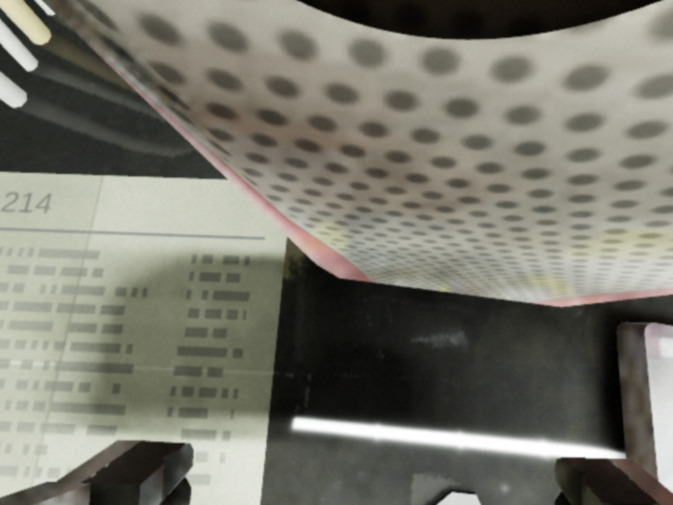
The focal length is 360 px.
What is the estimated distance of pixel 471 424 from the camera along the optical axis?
0.373ft

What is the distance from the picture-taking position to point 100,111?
0.504 feet

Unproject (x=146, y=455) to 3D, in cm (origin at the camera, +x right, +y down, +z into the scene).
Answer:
(-3.6, 3.9, 7.9)

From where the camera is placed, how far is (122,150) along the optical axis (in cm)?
14.9

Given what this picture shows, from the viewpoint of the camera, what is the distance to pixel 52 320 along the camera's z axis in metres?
0.140

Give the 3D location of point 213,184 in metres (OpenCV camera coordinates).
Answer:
(-0.044, -0.026, 0.141)

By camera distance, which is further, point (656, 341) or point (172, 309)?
point (172, 309)

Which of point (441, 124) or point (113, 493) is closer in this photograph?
point (441, 124)

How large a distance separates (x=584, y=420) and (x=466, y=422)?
3.8cm

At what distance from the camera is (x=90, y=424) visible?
0.132 m

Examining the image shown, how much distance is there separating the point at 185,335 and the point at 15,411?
0.057 metres

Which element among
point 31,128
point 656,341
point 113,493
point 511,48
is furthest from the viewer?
point 31,128

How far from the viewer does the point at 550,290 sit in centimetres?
7.1

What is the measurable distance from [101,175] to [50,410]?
0.080 metres

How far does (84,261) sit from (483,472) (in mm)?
152

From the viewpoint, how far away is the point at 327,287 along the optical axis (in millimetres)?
128

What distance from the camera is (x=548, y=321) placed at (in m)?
0.115

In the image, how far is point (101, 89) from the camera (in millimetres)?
155

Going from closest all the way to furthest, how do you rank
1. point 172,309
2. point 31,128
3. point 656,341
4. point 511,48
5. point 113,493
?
point 511,48 < point 113,493 < point 656,341 < point 172,309 < point 31,128

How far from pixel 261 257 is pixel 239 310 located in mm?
19

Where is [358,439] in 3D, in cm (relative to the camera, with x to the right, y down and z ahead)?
(0.8, 5.9, 11.8)

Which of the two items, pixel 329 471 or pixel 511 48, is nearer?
pixel 511 48

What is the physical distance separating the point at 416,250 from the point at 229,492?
0.108 metres
